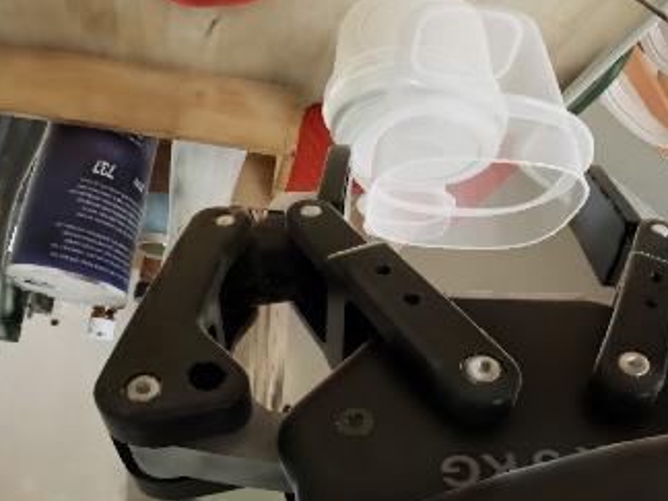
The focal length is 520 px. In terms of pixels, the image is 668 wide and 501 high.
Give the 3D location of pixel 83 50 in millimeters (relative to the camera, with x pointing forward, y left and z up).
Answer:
(311, 174, 131)

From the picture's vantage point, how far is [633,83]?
1.137 feet

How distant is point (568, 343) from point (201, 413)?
62mm

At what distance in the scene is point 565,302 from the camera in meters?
0.095

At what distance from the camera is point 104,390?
0.235 feet

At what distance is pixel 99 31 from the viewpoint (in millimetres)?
294

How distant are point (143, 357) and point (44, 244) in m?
0.250

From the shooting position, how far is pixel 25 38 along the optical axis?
297 millimetres

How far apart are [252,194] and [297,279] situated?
30.5 cm

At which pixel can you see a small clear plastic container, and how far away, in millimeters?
(458, 174), 182 millimeters

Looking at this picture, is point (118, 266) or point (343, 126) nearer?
point (343, 126)

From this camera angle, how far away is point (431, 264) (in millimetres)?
2008

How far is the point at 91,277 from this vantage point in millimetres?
291

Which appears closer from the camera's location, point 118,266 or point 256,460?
point 256,460

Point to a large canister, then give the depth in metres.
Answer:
[62,201], 0.292 metres

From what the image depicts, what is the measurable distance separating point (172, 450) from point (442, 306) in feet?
0.160

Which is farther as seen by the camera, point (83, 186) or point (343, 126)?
point (83, 186)

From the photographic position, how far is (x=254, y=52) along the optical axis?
310mm

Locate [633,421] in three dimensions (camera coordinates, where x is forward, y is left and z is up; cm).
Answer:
(7.0, -4.6, -2.8)
